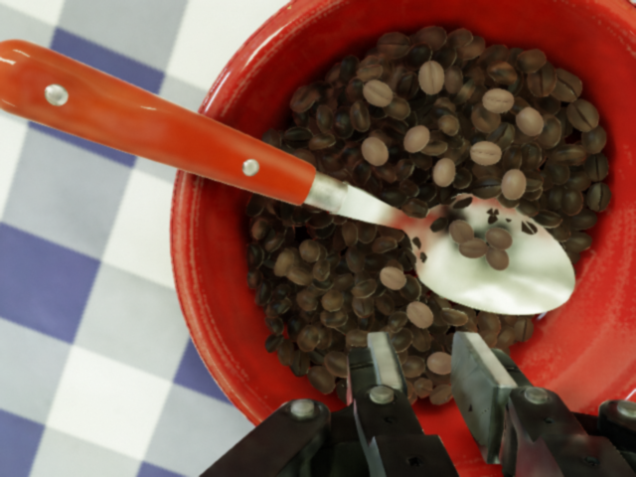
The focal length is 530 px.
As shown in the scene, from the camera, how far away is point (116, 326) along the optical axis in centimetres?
22.1

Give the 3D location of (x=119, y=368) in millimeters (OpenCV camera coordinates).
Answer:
(-84, 55, 225)

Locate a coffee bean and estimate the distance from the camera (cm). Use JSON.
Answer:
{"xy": [428, 79], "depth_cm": 16.5}

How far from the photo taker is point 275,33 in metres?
0.143

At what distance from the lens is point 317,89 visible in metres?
0.175

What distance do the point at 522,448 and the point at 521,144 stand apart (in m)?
0.105

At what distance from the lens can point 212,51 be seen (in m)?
0.198

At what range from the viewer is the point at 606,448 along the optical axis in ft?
0.315

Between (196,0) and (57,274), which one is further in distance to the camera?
(57,274)

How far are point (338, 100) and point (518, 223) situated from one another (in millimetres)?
78

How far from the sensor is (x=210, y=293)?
164mm

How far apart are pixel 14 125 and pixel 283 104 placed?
0.109 metres

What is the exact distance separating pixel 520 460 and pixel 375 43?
0.129 m

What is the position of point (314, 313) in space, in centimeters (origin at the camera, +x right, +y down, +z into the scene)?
(-0.1, 2.7, 19.2)

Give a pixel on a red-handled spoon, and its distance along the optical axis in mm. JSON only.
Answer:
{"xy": [153, 118], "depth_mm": 134}

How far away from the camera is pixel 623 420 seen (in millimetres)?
113

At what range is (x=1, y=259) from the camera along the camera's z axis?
21.6 cm

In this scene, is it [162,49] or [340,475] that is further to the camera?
[162,49]

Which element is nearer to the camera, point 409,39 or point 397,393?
point 397,393
